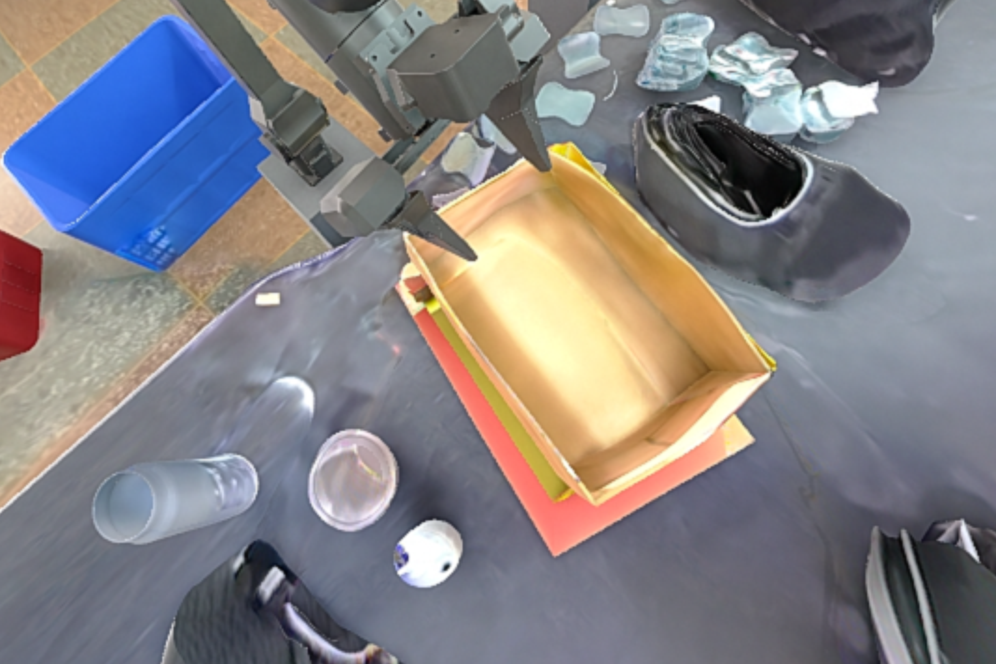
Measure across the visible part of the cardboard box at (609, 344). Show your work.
Actual size ≈ 30.4 cm
Opposite edges: (492, 179), (686, 452)
Apparent size = sqrt((686 - 492)^2 + (452 - 179)^2) = 335 px
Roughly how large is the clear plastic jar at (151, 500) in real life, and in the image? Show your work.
Actual size ≈ 16.2 cm
Opposite edges: (93, 517), (255, 471)
Apparent size = sqrt((255 - 93)^2 + (517 - 471)^2) = 168 px
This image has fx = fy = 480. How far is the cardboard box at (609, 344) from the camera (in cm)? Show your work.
Distance from the camera = focal length * actual size / apparent size = 480 * 30.4 / 335 = 43.6 cm
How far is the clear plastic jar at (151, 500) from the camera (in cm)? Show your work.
Distance from the camera = focal length * actual size / apparent size = 480 * 16.2 / 168 = 46.3 cm
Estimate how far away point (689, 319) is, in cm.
47.1
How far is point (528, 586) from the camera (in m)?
0.473
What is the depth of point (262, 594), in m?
0.490
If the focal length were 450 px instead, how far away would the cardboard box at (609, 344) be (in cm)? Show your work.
Distance from the camera = focal length * actual size / apparent size = 450 * 30.4 / 335 = 40.8 cm
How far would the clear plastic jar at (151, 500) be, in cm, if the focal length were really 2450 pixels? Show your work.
Distance from the camera = focal length * actual size / apparent size = 2450 * 16.2 / 168 = 236.2 cm
